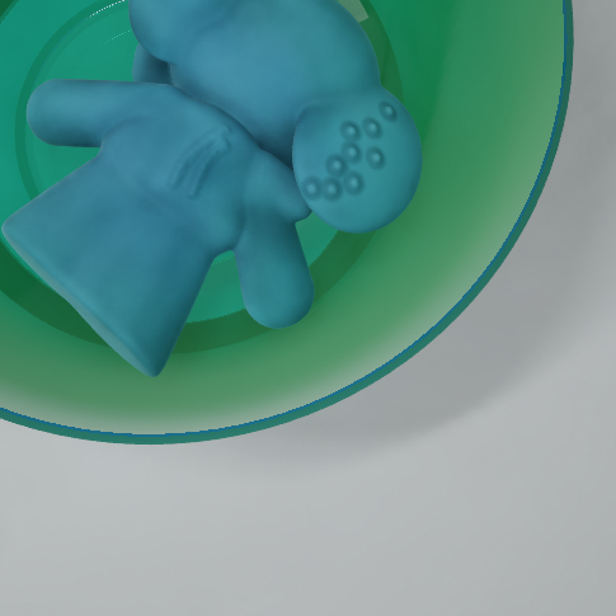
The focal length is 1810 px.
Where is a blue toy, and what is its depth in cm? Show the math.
Pixel: (245, 153)
Endpoints: (65, 299), (348, 11)
Apparent size = sqrt((348 - 65)^2 + (299 - 11)^2) = 404 px
Actual size: about 8.4 cm
Depth = focal length * actual size / apparent size = 1810 * 8.4 / 404 = 37.6 cm
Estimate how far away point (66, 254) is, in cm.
35.7
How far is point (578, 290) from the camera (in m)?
0.400
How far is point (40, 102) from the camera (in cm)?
38.0
